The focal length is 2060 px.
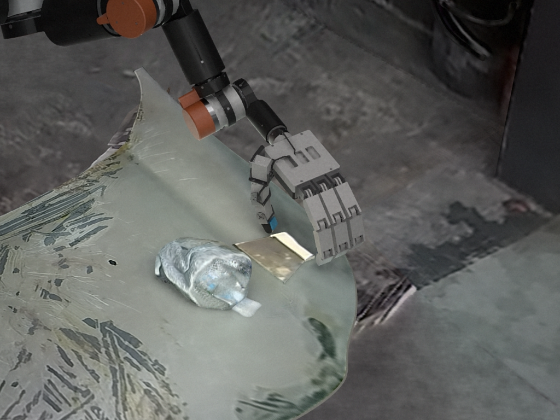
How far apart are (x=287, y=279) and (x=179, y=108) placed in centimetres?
57.1

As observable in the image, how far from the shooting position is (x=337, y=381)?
3.591 metres

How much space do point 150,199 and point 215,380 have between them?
534 mm

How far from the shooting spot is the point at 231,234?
3853 mm

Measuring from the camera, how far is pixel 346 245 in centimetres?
379.2

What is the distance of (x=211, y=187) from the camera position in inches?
156.58

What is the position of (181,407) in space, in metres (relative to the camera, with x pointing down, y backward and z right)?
(0.329, -3.437, -0.164)

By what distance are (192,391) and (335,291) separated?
0.429 m

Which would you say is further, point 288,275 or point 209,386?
point 288,275

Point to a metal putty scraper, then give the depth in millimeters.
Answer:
[266,250], 3822 millimeters

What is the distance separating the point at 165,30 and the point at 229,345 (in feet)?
2.142

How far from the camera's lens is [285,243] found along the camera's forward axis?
384.8cm

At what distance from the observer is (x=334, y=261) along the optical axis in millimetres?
3867

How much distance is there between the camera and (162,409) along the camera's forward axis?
342.5 cm

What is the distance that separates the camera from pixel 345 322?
3.724 metres

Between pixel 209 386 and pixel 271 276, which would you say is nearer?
pixel 209 386

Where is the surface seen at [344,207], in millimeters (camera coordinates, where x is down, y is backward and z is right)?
(-4, -3759, 118)
